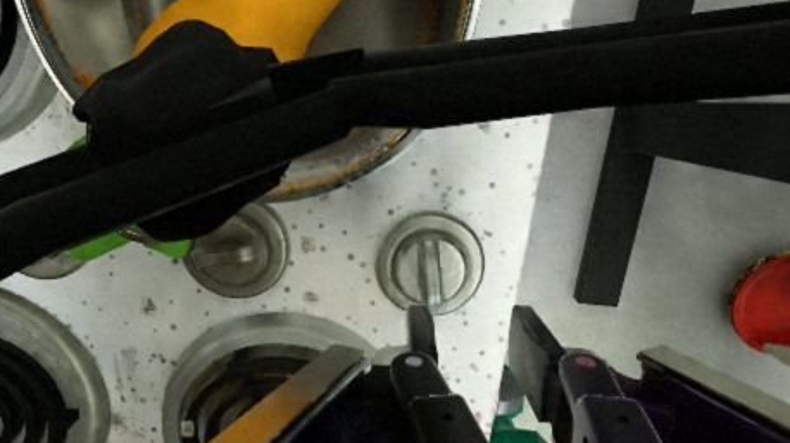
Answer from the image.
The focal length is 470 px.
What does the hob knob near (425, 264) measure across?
Something like 35 millimetres.
